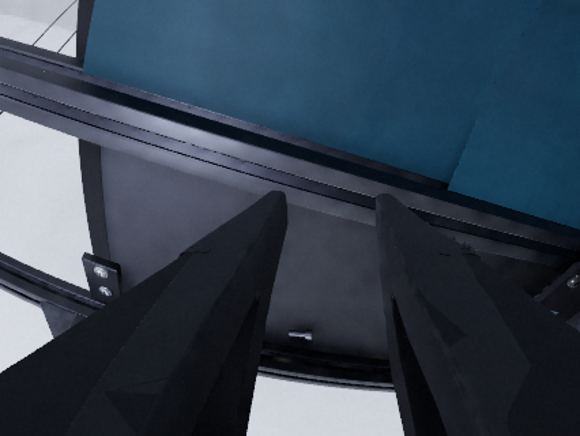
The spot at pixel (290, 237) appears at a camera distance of 17.7 centimeters.
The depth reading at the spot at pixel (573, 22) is 9.0 centimeters.
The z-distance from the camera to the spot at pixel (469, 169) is 12.8 centimeters.
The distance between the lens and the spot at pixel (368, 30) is 10.4 centimeters.
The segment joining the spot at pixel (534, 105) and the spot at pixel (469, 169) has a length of 3.5 centimeters.
